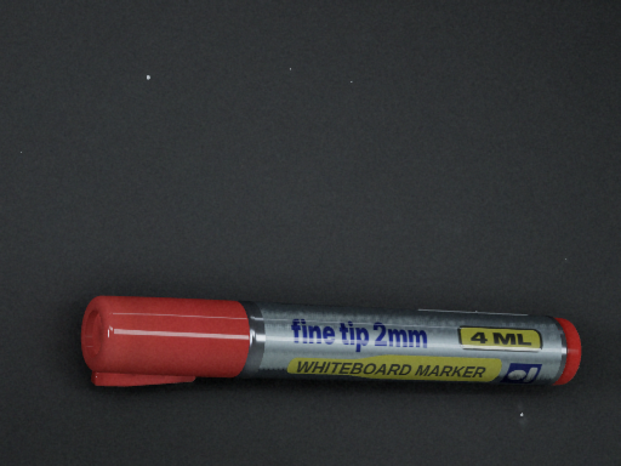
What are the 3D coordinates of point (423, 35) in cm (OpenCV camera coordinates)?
(2.9, -5.0, 44.9)

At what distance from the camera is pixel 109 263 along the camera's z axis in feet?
1.323

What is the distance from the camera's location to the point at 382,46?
17.45 inches

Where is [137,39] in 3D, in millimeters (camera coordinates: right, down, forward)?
(-40, -45, 412)

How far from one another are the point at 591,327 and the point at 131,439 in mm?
133

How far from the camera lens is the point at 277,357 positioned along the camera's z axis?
0.402m

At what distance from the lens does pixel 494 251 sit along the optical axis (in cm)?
45.3

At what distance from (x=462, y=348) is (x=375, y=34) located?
0.082 metres

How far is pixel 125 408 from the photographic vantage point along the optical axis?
40.2cm

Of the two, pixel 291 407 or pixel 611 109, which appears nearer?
pixel 291 407

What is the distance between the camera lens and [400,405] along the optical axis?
436 mm

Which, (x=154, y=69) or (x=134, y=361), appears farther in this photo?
(x=154, y=69)

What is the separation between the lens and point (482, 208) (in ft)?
1.486

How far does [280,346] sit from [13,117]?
0.260 feet

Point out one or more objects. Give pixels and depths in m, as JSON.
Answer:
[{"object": "marker", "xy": [482, 344], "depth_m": 0.427}]

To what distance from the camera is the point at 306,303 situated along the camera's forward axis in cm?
41.3

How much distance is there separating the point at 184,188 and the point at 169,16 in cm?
4.1

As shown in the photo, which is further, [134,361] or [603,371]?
[603,371]
